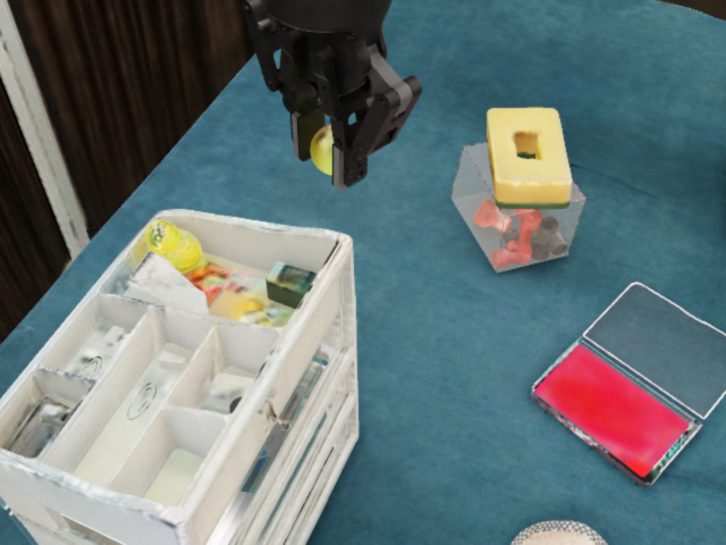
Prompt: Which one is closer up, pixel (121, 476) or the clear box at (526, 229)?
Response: Pixel (121, 476).

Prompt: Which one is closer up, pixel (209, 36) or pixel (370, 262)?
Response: Pixel (370, 262).

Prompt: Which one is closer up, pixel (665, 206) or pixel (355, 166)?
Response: Pixel (355, 166).

